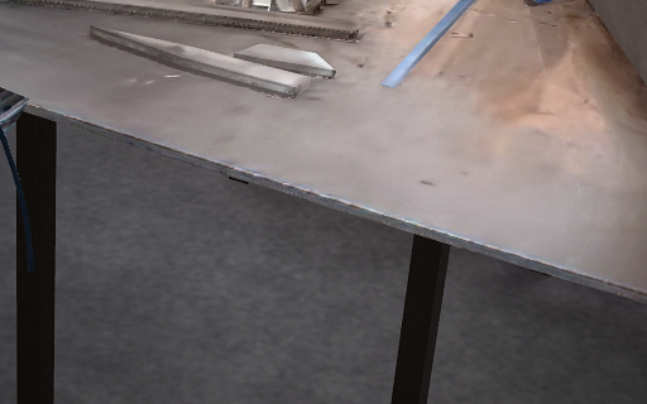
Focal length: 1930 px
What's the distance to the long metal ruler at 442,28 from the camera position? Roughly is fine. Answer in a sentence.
Relative to the camera, the long metal ruler at 442,28 sits at a depth of 12 feet.
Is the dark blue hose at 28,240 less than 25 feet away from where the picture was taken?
yes
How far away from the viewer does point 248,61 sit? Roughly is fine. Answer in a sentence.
The distance from the camera to point 248,61 comes out to 11 feet.
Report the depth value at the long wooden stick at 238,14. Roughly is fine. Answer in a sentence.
The long wooden stick at 238,14 is at a depth of 12 feet.
